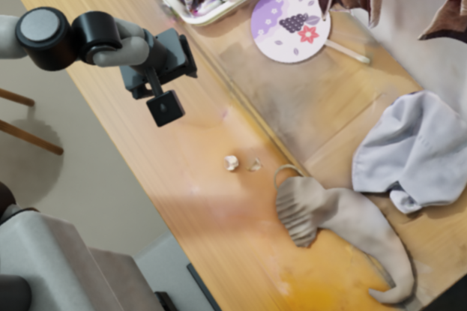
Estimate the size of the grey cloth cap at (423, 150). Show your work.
Physical size ≈ 18.9 cm
Endpoints: (389, 197), (454, 109)
Size in pixels = √((454 − 389)² + (197 − 109)²) = 109 px
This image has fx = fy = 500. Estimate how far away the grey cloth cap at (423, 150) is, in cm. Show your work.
Depth = focal length × physical size ÷ size in pixels = 500 × 18.9 ÷ 109 = 86.7 cm
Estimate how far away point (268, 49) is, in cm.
103.3
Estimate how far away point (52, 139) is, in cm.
195.8
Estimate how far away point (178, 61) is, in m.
0.732
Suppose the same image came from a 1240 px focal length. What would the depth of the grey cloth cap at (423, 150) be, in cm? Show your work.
Depth = focal length × physical size ÷ size in pixels = 1240 × 18.9 ÷ 109 = 215.0 cm
